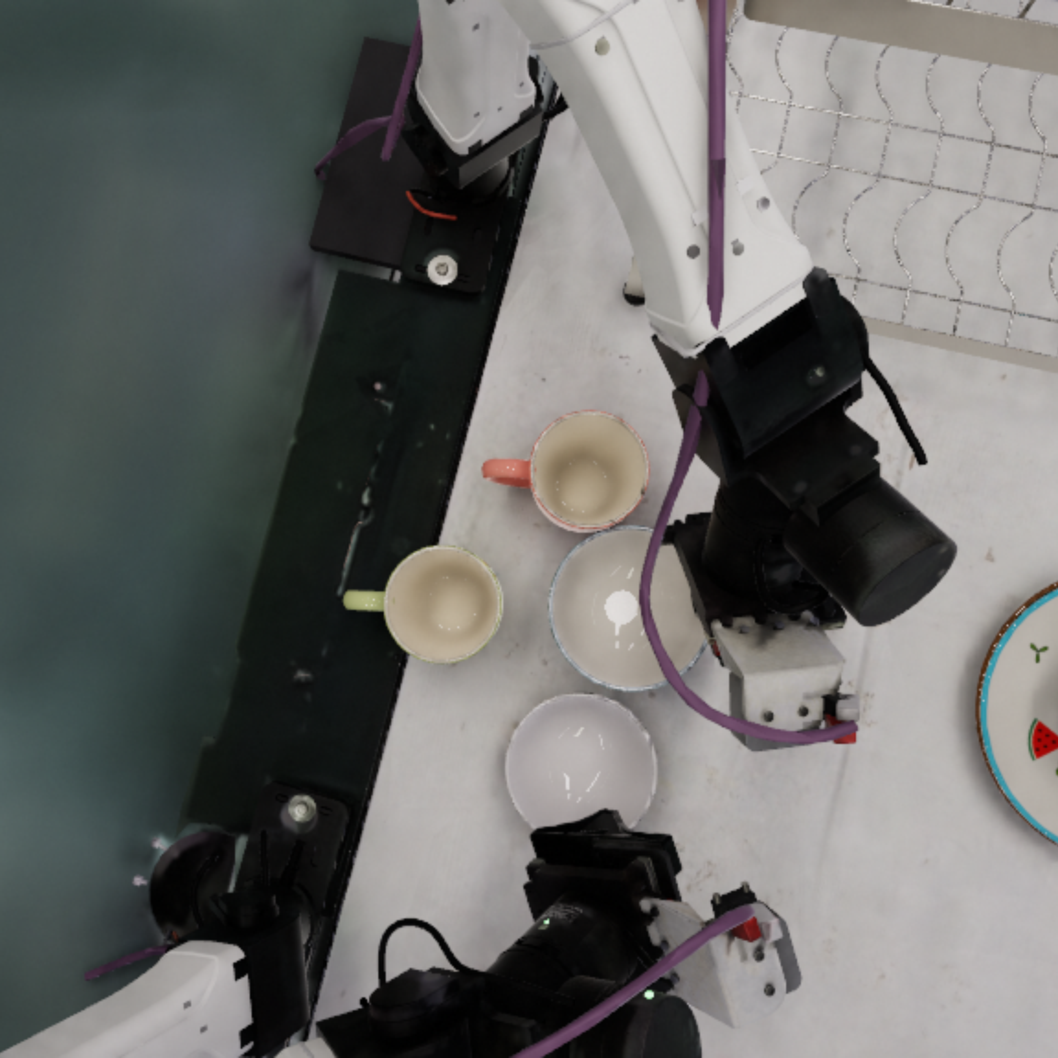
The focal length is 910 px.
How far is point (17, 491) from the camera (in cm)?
75.7
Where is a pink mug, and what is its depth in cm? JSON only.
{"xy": [597, 489], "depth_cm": 72.6}
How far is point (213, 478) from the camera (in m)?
0.749
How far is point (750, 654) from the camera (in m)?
0.493
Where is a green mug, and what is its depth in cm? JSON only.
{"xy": [430, 590], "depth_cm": 72.8}
